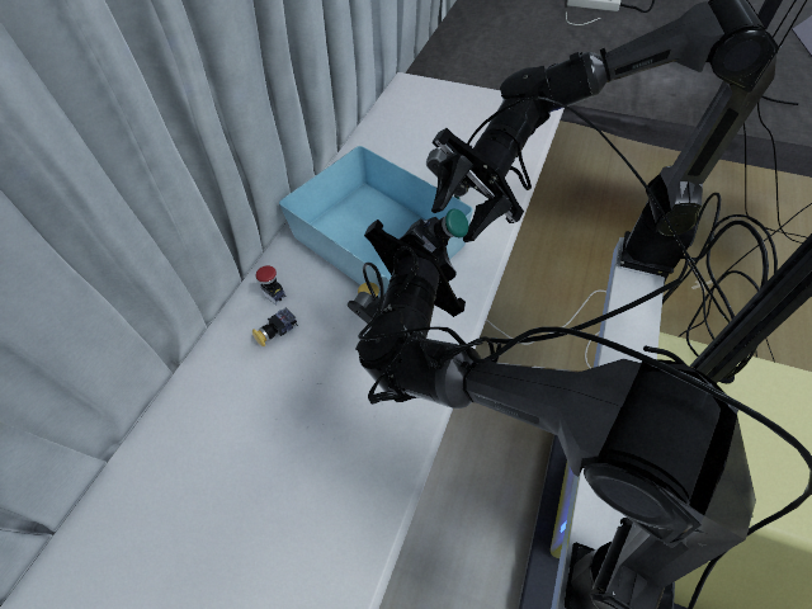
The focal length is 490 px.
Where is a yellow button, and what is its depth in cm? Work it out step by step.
Position in the image: (282, 320)
Endpoints: (256, 341), (293, 314)
Size in pixels = sqrt((293 - 256)**2 + (341 - 314)**2) = 46 px
True size ~ 8.0 cm
Depth = focal length * true size / size in pixels = 490 * 8.0 / 46 = 85.2 cm
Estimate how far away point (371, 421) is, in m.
0.797
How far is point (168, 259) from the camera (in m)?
0.768
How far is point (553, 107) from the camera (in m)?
0.672
